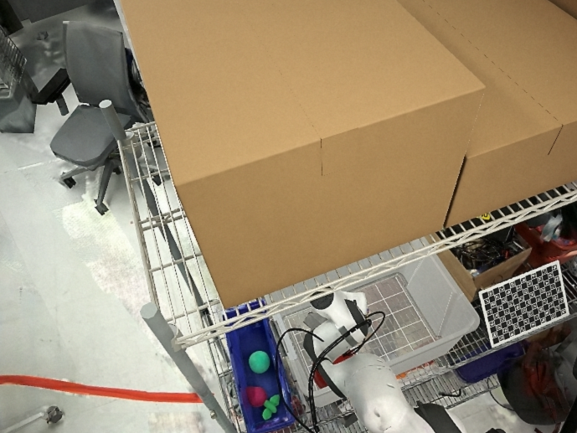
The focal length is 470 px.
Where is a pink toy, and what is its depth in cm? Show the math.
Position in the image: (255, 399)
Edges: (251, 386), (276, 412)
Size in the image = √((276 − 251)² + (412 − 386)²) = 36 px
True size ≈ 10.7 cm
Distance from the camera = focal length × true size ÷ size in the image = 470 × 10.7 ÷ 36 = 139.7 cm
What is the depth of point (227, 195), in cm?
56.7
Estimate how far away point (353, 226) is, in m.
0.719
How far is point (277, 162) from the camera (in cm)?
55.5
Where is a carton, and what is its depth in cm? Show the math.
Position in the image: (326, 151)
Edges: (165, 154), (448, 50)
Size in the image = √((448 − 165)² + (154 − 50)²) = 302 px
True size ≈ 39.7 cm
Distance from the camera = focal length × true size ÷ size in the image = 470 × 39.7 ÷ 302 = 61.8 cm
